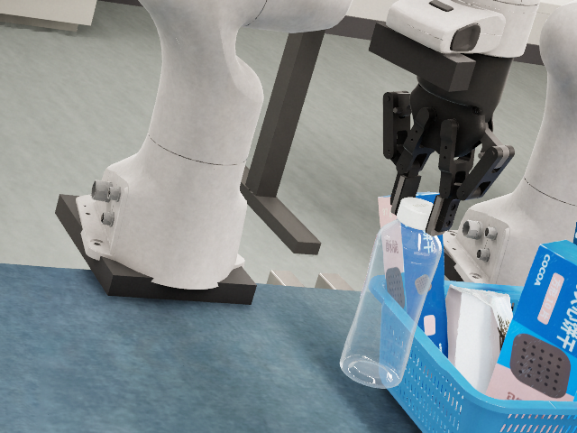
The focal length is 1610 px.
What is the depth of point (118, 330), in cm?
163.8
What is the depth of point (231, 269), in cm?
178.8
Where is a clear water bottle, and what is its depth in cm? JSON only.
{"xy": [395, 270], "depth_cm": 141.2}
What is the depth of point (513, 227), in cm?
195.1
